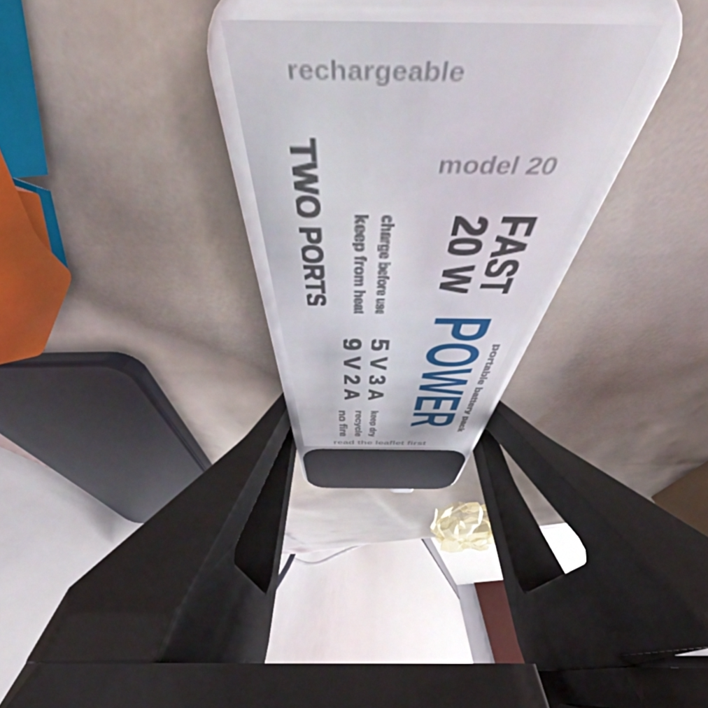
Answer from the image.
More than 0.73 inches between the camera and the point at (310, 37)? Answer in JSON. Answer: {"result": true}
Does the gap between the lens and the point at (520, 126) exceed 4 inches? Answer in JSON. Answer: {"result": false}
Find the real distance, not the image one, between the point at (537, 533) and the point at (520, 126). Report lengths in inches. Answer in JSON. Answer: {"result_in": 4.3}
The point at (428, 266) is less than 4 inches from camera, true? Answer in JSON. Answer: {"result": true}
